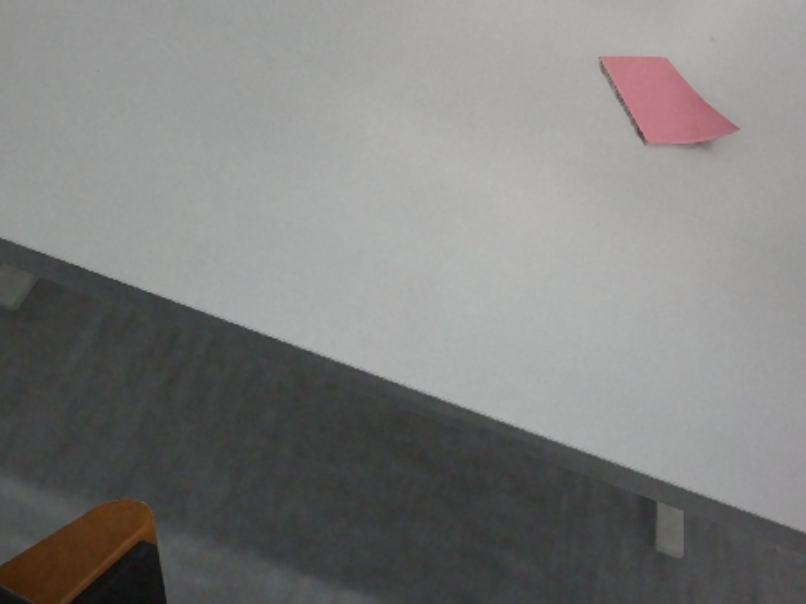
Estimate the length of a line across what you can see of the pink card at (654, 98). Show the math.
Actual size ≈ 6.9 cm
Edge pixels: (610, 56), (699, 141)
Apparent size = √((699 − 610)² + (141 − 56)²) = 123 px
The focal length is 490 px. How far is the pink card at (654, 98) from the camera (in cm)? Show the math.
Distance = focal length × actual size / apparent size = 490 × 6.9 / 123 = 27.5 cm
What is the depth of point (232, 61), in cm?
22.3
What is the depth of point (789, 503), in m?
0.19
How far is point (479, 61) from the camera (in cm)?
25.9
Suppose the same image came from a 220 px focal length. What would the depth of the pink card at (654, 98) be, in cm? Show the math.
Distance = focal length × actual size / apparent size = 220 × 6.9 / 123 = 12.3 cm
